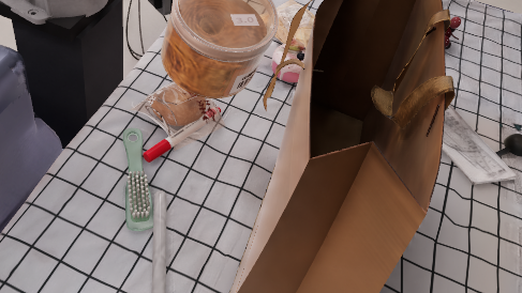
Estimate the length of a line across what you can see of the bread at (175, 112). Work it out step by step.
Physical size ≈ 9.5 cm
Endpoints: (162, 86), (191, 143)
Size in the image = √((191 - 162)² + (143 - 86)²) = 64 px
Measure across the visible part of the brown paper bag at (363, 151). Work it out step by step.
Physical size ≈ 14.0 cm
Endpoints: (283, 134), (439, 168)
Size in the image = √((439 - 283)² + (168 - 134)²) = 160 px
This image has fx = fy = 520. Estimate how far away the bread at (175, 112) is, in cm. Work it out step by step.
Depth = focal length × physical size / size in the image = 520 × 9.5 / 64 = 77.2 cm
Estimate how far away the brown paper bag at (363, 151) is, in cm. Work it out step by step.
Depth = focal length × physical size / size in the image = 520 × 14.0 / 160 = 45.5 cm
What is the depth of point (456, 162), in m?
0.794
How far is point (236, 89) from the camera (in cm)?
43.3
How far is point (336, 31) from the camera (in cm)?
75.2
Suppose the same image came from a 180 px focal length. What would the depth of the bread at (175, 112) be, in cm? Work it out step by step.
Depth = focal length × physical size / size in the image = 180 × 9.5 / 64 = 26.7 cm
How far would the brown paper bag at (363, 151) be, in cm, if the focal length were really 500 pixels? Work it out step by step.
Depth = focal length × physical size / size in the image = 500 × 14.0 / 160 = 43.8 cm
